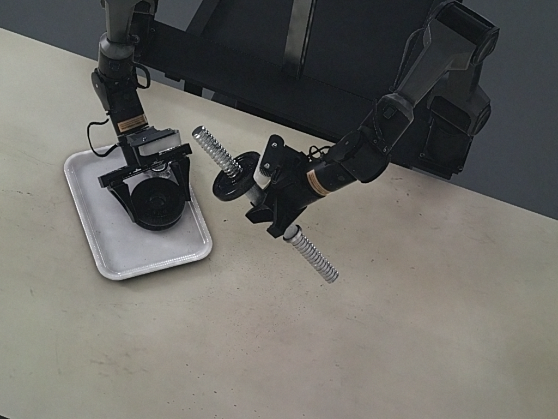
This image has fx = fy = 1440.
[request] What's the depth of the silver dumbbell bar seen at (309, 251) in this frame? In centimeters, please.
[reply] Approximately 228 cm.
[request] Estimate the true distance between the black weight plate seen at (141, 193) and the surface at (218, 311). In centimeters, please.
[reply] Approximately 25 cm.
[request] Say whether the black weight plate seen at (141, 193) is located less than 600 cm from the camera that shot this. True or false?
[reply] True.
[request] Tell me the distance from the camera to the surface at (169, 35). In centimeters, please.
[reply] Approximately 263 cm.
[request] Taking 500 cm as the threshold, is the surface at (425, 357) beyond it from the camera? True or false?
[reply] False.
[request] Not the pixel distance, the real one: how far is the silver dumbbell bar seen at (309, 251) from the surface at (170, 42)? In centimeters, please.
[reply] Approximately 56 cm.
